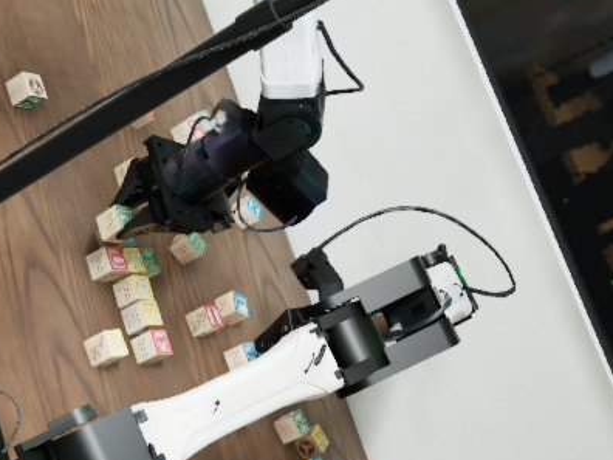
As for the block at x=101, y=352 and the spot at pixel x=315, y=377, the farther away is the block at x=101, y=352.
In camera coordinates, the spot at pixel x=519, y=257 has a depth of 5.2 feet.
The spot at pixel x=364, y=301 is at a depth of 3.5 feet.
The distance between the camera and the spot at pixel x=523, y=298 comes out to 5.2 feet.
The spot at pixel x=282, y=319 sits 4.6 feet from the camera.
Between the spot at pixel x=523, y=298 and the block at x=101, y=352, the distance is 2.0 feet.
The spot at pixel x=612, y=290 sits 5.1 feet from the camera.
